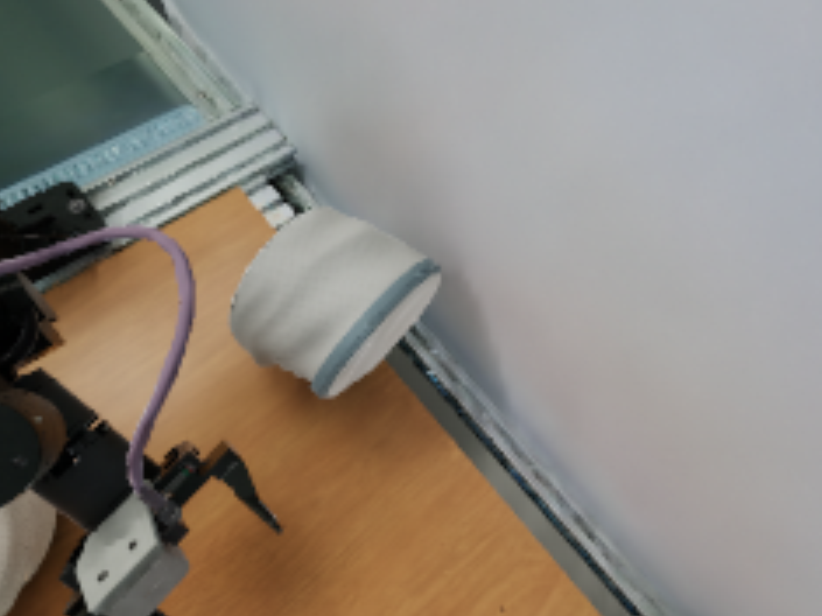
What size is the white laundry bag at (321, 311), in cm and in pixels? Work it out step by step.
Actual size ≈ 14.4 cm
Opposite edges: (285, 370), (374, 227)
Size in pixels = √((374 - 285)² + (370 - 227)²) = 168 px
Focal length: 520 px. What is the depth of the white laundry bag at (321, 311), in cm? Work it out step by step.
Distance = focal length × actual size / size in pixels = 520 × 14.4 / 168 = 44.6 cm
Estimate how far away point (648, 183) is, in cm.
26.6
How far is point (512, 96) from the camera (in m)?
0.305
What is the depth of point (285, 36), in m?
0.488
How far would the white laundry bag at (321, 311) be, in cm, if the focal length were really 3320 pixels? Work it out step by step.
Distance = focal length × actual size / size in pixels = 3320 × 14.4 / 168 = 284.6 cm
